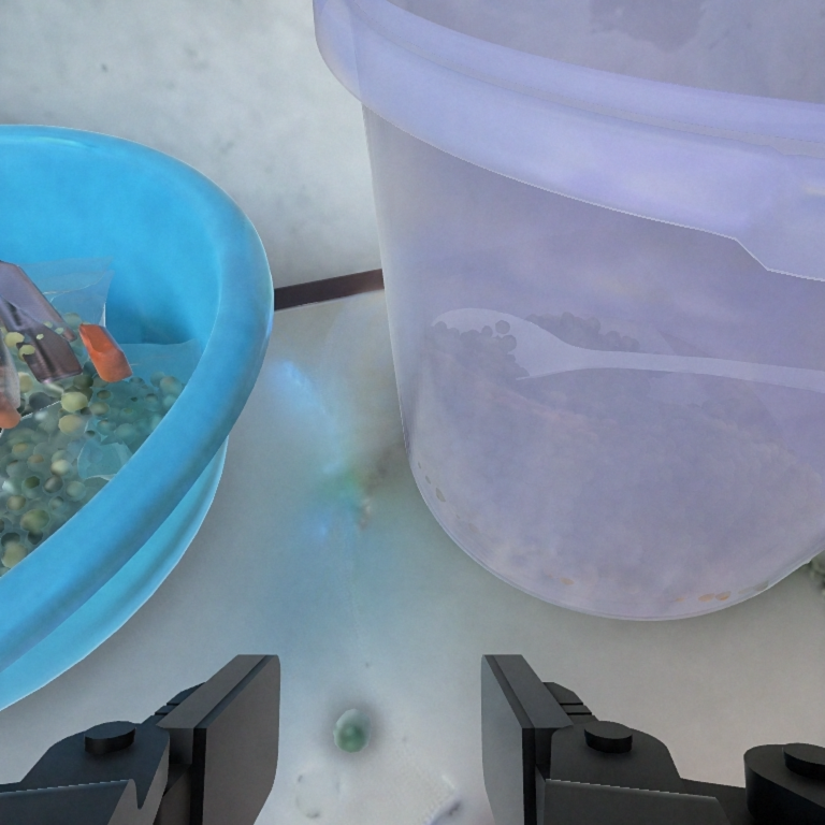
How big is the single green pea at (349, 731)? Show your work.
Actual size ≈ 1.2 cm
Endpoints: (333, 731), (371, 731)
Size in pixels = 371 − 333 = 38 px
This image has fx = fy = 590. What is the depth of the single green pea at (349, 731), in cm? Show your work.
Distance from the camera = focal length × actual size / size in pixels = 590 × 1.2 / 38 = 18.6 cm
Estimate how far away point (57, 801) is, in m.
0.042
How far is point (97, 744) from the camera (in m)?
0.061
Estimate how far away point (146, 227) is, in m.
0.239
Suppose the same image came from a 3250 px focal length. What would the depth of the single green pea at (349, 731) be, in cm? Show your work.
Distance from the camera = focal length × actual size / size in pixels = 3250 × 1.2 / 38 = 102.6 cm
